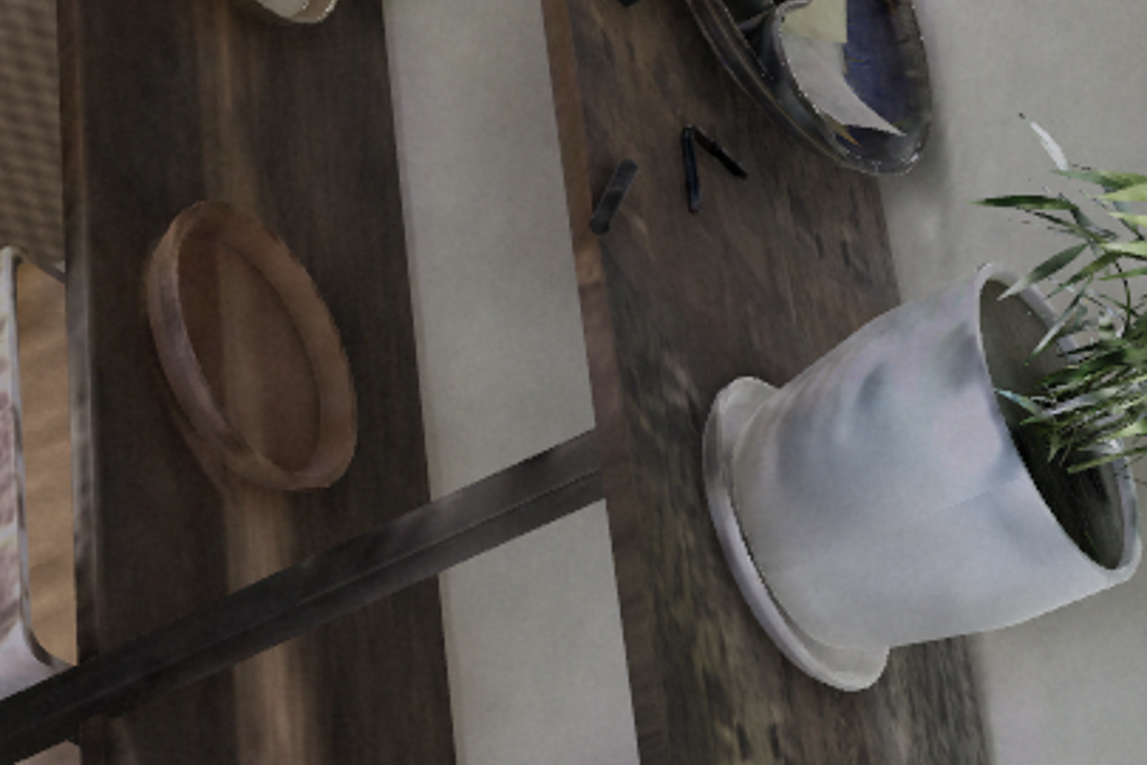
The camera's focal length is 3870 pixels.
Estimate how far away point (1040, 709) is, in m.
2.108
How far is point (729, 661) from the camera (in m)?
1.848
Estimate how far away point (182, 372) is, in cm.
215.0
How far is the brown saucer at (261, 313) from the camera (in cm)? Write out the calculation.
Real span ≈ 17.8 cm
Edges: (181, 211), (320, 489)
Apparent span = sqrt((320 - 181)^2 + (489 - 211)^2) = 311 px
Depth = focal length * real span / apparent span = 3870 * 17.8 / 311 = 221.5 cm
